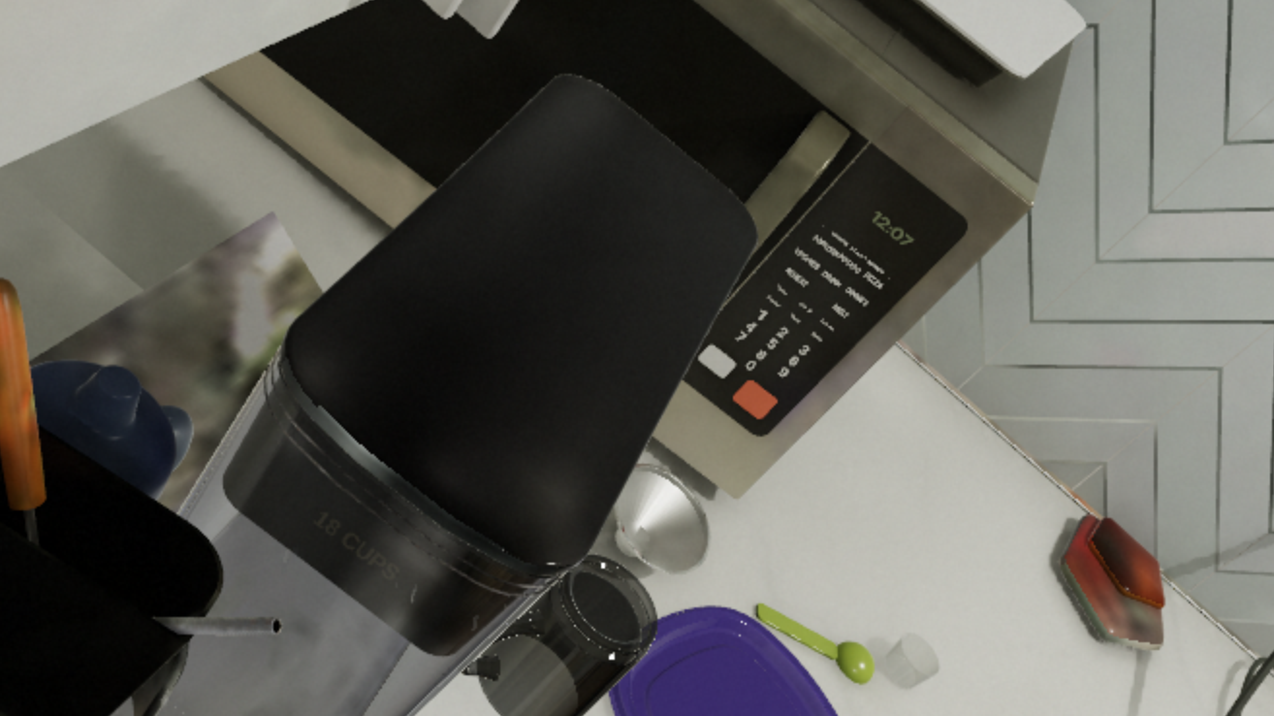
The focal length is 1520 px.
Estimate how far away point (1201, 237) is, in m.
1.328
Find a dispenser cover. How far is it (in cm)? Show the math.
Location: (605, 293)
Endpoints: (409, 215), (659, 421)
Size in the image = √((659 - 409)² + (421 - 215)²) = 324 px
True size ≈ 14.3 cm
Depth = focal length × true size / size in the image = 1520 × 14.3 / 324 = 67.1 cm
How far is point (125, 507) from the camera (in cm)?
60.7
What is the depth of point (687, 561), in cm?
102.4
